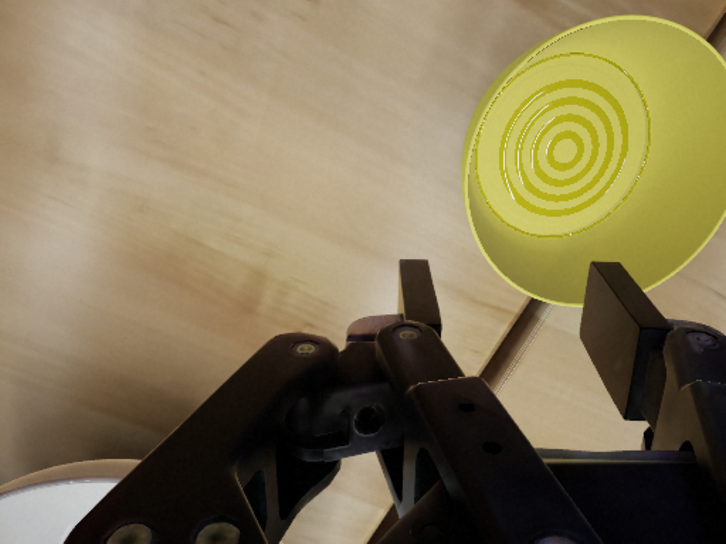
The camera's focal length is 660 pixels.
Query: What is the distance between the camera and the spot at (x=87, y=267)? Give it in m. Answer in a sentence.
Result: The spot at (x=87, y=267) has a depth from the camera of 0.302 m.
Query: Measure the straight-line distance from the spot at (x=542, y=10) to the spot at (x=87, y=267). Give it in m. Answer in a sentence.
Result: The spot at (x=87, y=267) lies at a distance from the spot at (x=542, y=10) of about 0.232 m.
Query: Measure the straight-line distance from the spot at (x=92, y=191) to the spot at (x=53, y=325). Give it in m. Answer in a sentence.
Result: The spot at (x=92, y=191) and the spot at (x=53, y=325) sit about 0.069 m from each other.
